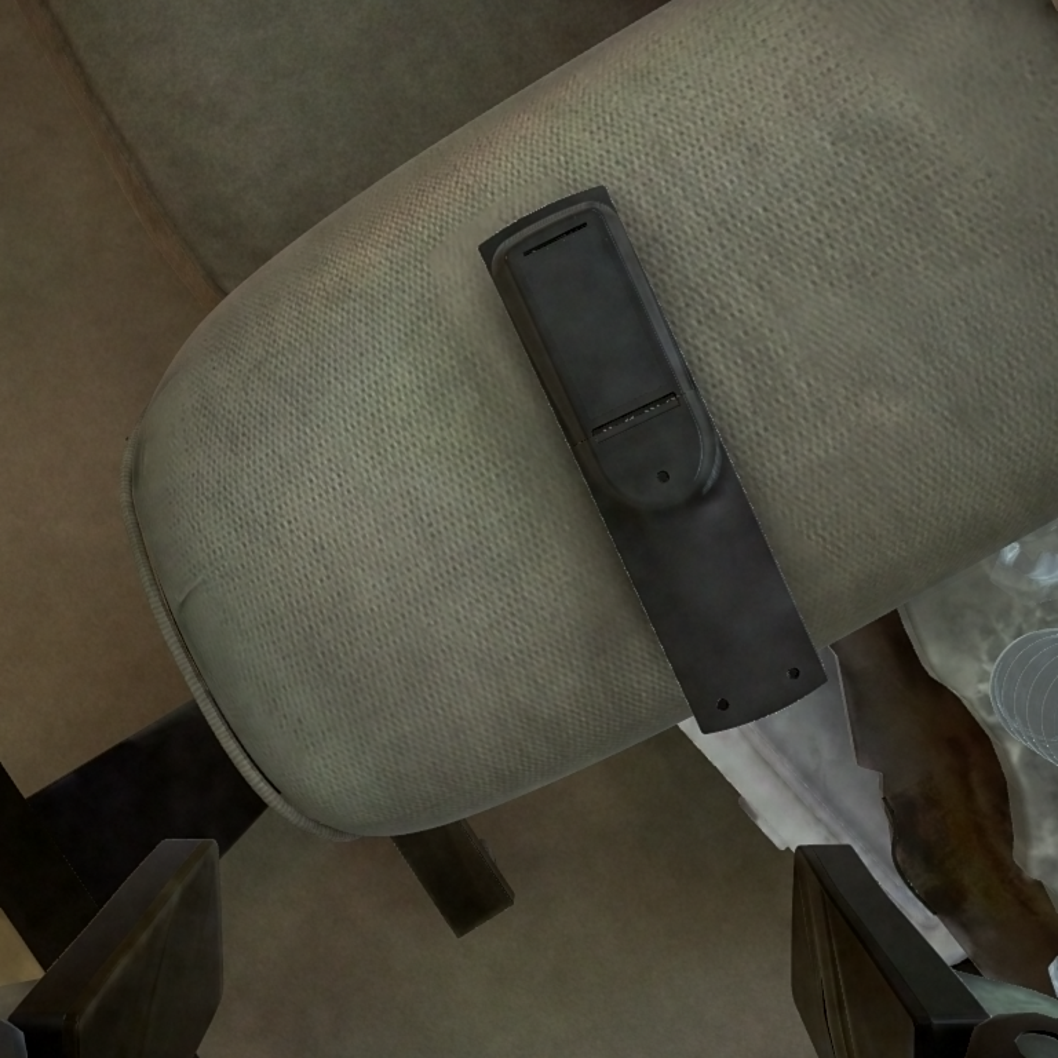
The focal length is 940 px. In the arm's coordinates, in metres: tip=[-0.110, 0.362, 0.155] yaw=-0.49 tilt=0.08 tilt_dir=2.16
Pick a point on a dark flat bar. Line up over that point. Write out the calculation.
Dark flat bar: at (670, 553)
Going straight down, the gripper lands at: (561, 614)
Error right in the picture ≈ 0.039 m
Error up in the picture ≈ 0.025 m
Picture right, in the arm's axes = (cos(yaw), sin(yaw)) = (cos(-0.49), sin(-0.49)) = (0.882, -0.471)
Picture up, in the arm's axes = (-sin(yaw), cos(yaw)) = (0.471, 0.882)
Move = error right · picture right + error up · picture up = 0.039 · (0.882, -0.471) + 0.025 · (0.471, 0.882) = (0.046, 0.004) m
Target = tip + move = (-0.110, 0.362) + (0.046, 0.004) = (-0.064, 0.366) m
Distance to move = √(0.046² + 0.004²) = 0.046 m
Already lined up (within 0.02 m)? 0.046 ≥ 0.02, so no
